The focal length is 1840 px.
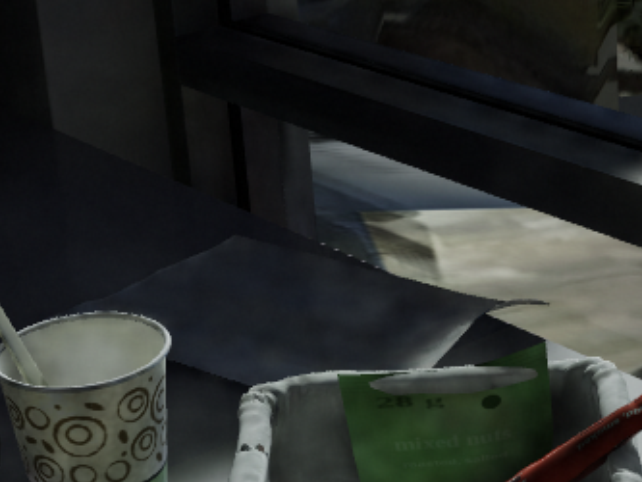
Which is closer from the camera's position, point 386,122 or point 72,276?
point 72,276

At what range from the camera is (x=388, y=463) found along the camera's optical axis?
0.896 metres

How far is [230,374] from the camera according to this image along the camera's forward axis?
111.2cm

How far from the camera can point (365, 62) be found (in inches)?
59.31

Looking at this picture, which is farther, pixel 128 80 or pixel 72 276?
pixel 128 80

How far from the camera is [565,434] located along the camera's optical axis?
3.007 ft

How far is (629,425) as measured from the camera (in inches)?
32.25

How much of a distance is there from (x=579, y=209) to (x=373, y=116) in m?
0.226

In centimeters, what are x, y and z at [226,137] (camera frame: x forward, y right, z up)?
(170.1, -8.7, 9.5)

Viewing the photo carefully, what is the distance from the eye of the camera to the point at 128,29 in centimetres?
164.6

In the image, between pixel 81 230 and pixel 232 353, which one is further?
pixel 81 230

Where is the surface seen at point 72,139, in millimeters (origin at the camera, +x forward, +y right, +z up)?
(1577, -213, 87)

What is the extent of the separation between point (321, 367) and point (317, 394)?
0.699 feet

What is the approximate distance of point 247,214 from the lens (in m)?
1.377

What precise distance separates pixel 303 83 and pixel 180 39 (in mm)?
183

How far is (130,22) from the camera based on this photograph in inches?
64.76

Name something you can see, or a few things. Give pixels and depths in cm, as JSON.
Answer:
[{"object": "red stick packet", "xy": [560, 465], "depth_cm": 82.9}, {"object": "patterned paper cup", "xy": [85, 423], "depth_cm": 87.7}, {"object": "spoon", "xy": [27, 369], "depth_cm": 91.7}]

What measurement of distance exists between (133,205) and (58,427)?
0.550 m
